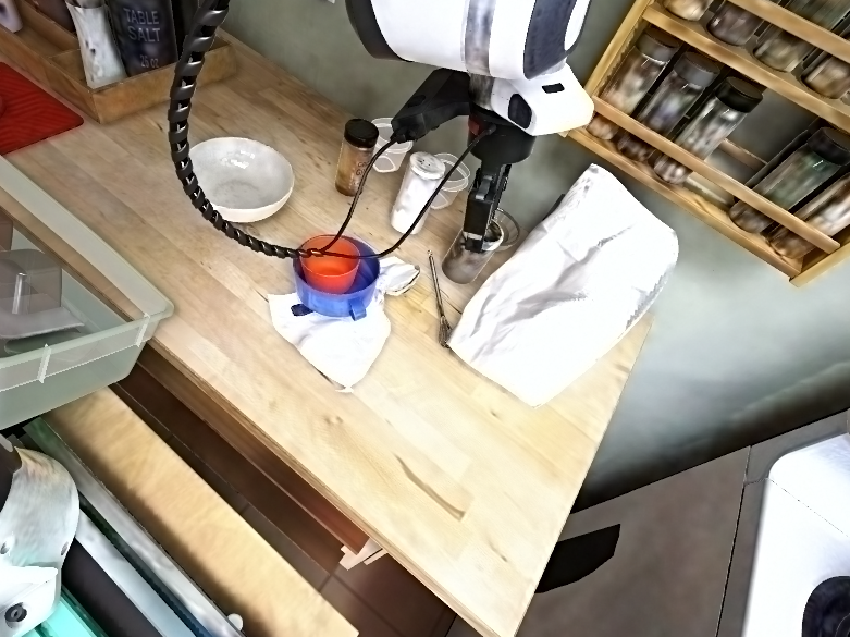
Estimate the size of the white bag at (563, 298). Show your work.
Real size ~ 26.7 cm
Edge pixels: (491, 378), (646, 208)
Size in the image = sqrt((646 - 491)**2 + (378 - 208)**2) = 230 px
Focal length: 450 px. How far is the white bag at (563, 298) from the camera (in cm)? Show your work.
Distance from the camera = focal length * real size / size in the image = 450 * 26.7 / 230 = 52.2 cm
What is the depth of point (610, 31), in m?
0.537
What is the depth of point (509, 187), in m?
0.734
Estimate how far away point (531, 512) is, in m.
0.486
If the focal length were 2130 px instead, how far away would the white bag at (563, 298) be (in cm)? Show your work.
Distance from the camera = focal length * real size / size in the image = 2130 * 26.7 / 230 = 247.3 cm
